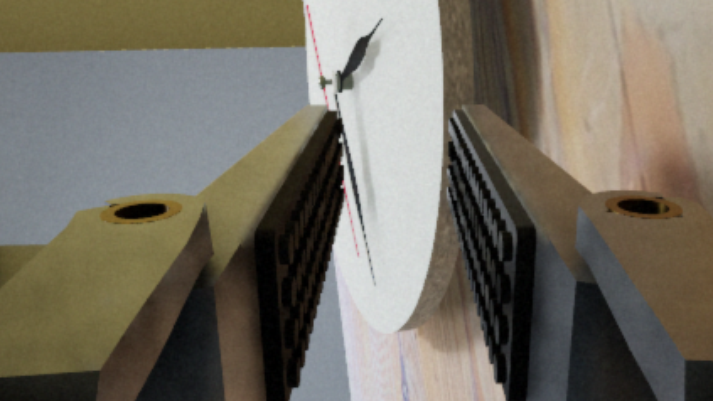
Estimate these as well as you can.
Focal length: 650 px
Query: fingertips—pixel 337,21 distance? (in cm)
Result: 16.4cm
